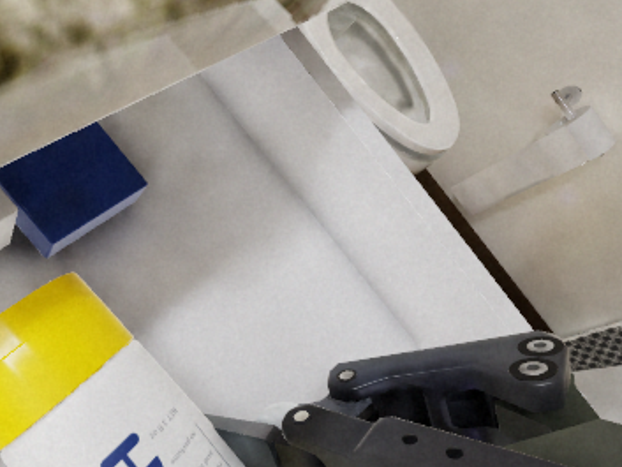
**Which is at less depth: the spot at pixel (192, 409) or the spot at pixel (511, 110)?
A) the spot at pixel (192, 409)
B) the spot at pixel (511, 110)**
A

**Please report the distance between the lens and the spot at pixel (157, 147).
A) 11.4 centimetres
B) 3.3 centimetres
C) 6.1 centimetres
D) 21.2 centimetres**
D

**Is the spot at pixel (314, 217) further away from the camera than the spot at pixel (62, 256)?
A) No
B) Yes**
B

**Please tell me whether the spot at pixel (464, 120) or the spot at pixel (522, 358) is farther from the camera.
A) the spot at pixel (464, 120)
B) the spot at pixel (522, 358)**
A

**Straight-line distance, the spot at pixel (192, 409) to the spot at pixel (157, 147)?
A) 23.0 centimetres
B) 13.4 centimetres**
B

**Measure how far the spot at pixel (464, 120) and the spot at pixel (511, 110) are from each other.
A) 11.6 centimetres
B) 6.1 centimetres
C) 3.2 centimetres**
A

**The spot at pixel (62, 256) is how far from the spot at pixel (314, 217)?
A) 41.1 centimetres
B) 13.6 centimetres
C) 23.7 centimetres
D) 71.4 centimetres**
B

